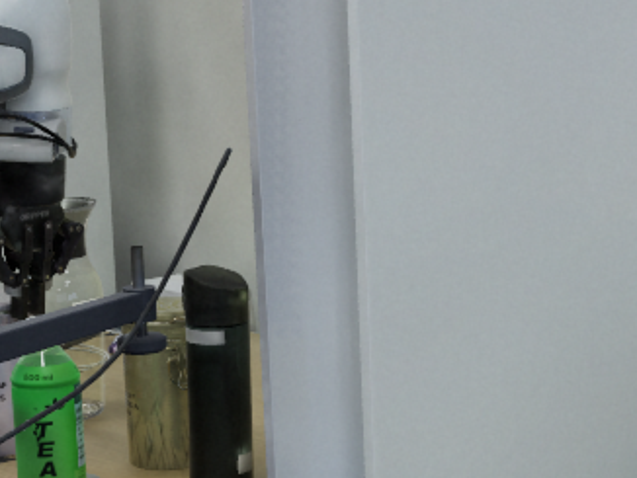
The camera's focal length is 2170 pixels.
the black thermos bottle at <217, 375> z distance from camera:
2.11 meters
point <65, 408> distance from the black thermos bottle at <217, 375>:
0.17 meters
point <112, 2> depth estimate:
3.26 meters
range to point <57, 10>:
2.21 meters
farther object (point <43, 61> | point <342, 121>):
point <43, 61>
point <65, 408> z distance from camera:
2.01 meters
